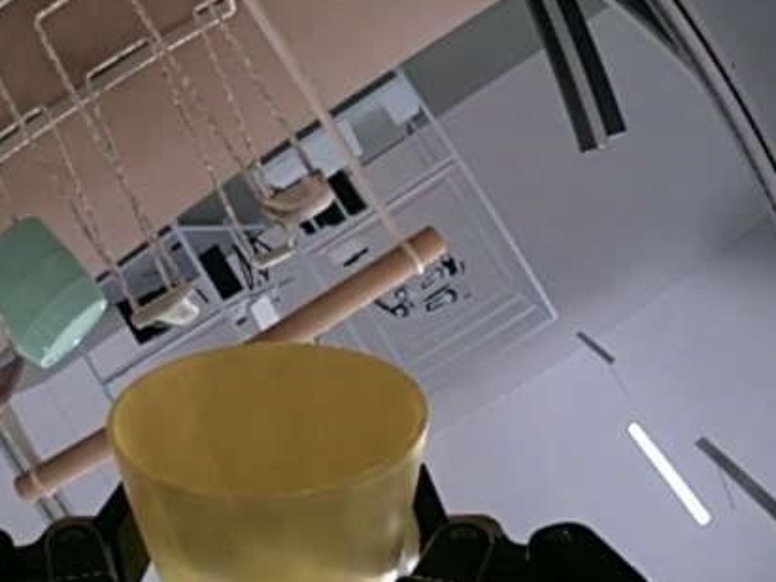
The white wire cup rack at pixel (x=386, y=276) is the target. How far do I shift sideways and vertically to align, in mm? Right: 41mm; up: 49mm
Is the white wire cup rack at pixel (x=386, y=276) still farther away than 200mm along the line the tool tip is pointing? No
